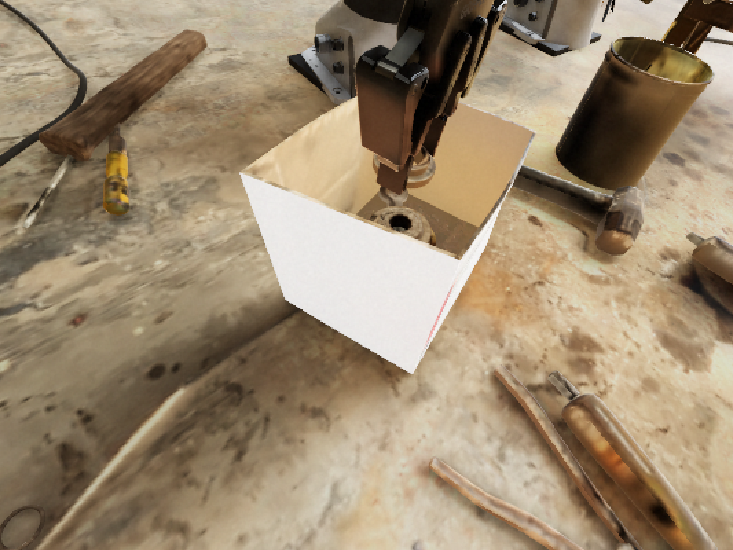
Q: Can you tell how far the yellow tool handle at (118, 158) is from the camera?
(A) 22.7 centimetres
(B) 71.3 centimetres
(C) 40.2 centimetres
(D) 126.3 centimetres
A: C
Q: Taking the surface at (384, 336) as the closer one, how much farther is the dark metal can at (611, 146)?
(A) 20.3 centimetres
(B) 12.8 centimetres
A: B
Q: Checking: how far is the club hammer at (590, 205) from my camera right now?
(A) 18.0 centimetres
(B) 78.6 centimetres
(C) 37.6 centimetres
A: C
